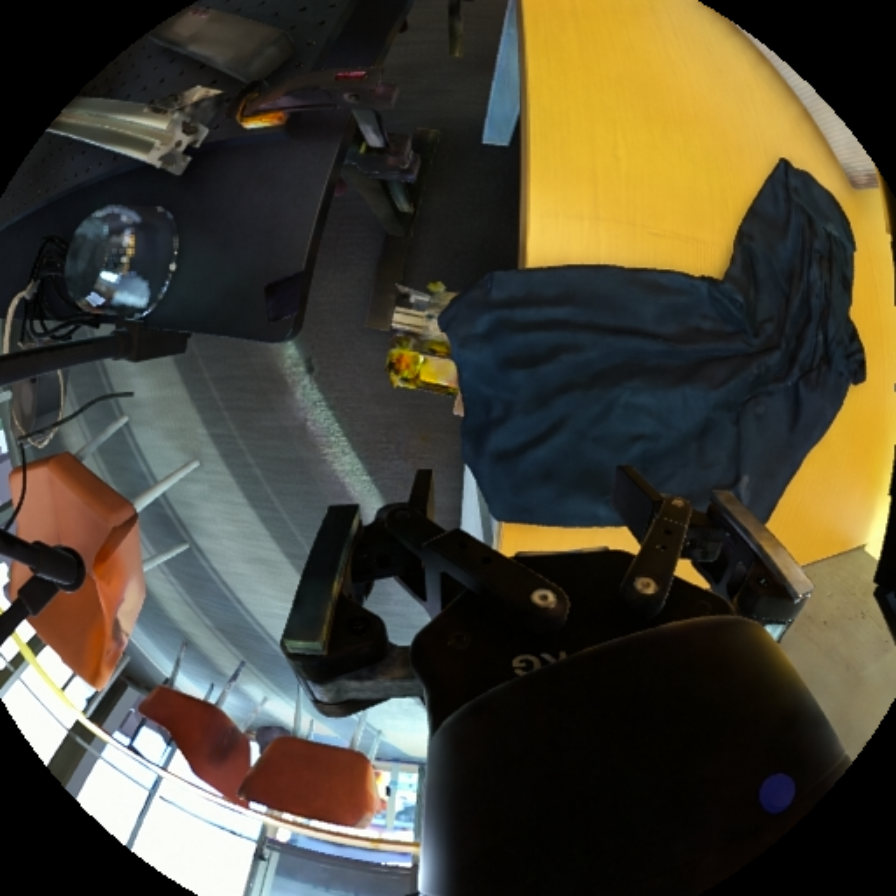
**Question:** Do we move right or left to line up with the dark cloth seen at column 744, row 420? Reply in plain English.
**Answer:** The dark cloth seen at column 744, row 420 is positioned to the gripper's right.

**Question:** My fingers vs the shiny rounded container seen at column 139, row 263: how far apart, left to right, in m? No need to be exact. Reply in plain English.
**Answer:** The arm's lateral step to align the jaws with the shiny rounded container seen at column 139, row 263 is 0.24 m to the left.

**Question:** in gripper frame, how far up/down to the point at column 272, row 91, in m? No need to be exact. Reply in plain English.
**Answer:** In the gripper frame, the vertical correction needed to align with the point at column 272, row 91 is 0.23 m up.

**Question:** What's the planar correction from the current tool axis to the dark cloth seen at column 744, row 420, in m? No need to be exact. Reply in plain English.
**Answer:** The in-plane displacement from the gripper axis to the dark cloth seen at column 744, row 420 amounts to 0.23 m to the right and 0.01 m up.

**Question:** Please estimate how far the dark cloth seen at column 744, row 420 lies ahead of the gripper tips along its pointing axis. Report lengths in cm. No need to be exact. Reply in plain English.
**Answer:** The forward offset of the dark cloth seen at column 744, row 420 from the gripper's fingertips along the gripper's pointing direction is 9 cm.

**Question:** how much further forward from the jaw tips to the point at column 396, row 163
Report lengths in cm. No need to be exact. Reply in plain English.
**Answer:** The along-axis distance from the fingertips to the point at column 396, row 163 works out to 11 cm.

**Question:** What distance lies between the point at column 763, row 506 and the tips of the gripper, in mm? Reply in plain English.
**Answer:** The gap from the gripper tips to the point at column 763, row 506 is around 324 mm.

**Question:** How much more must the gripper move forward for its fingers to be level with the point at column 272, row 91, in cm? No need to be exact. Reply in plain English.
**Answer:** The approach depth from the fingertips to the point at column 272, row 91 is about 2 cm.

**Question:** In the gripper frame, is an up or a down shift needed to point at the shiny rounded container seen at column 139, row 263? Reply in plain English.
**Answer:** In the end effector's frame, pointing straight at the shiny rounded container seen at column 139, row 263 requires the gripper to move up.

